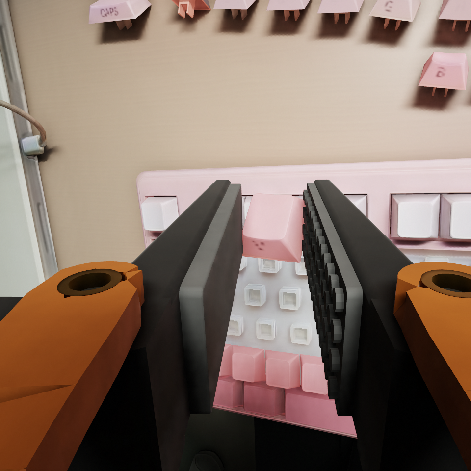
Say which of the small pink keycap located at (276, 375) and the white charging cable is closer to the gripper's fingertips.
small pink keycap
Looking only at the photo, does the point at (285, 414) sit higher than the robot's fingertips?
no
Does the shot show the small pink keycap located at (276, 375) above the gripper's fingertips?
no
